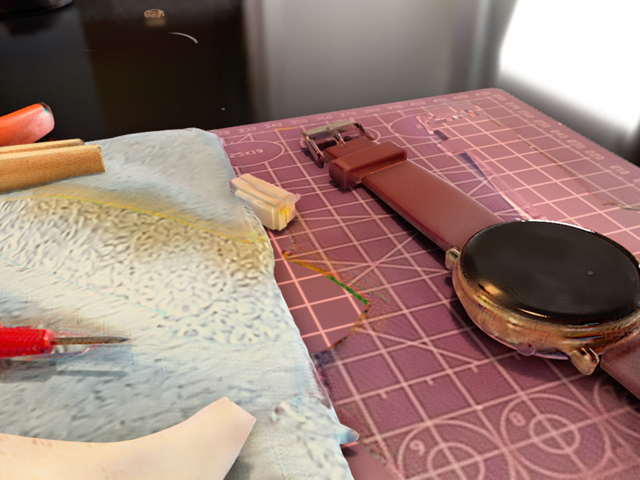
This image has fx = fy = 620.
Estimate depth: the wooden clothespin at (53, 156). Use inches. Roughly is fine. Answer: 7 inches
Camera distance of the red test probe at (9, 344)? Use inches. Roughly is fine. Answer: 5 inches
The burgundy strap round watch at (565, 315) and the point at (59, 314): distance? Use inches. Roughly is fine. Answer: 4 inches
Verify: the point at (7, 207) has smaller depth from the camera than the burgundy strap round watch at (565, 315). Answer: no
Which is closer to the camera if you compare the point at (110, 429) and the point at (59, 314)? Answer: the point at (110, 429)
I want to know how far the red test probe at (9, 344) is from the wooden clothespin at (53, 156). Use inches. Roughly is fine. Answer: 3 inches
Give the depth of the point at (108, 82) relative to the camera. Use inches. Roughly is fine. Answer: 11 inches
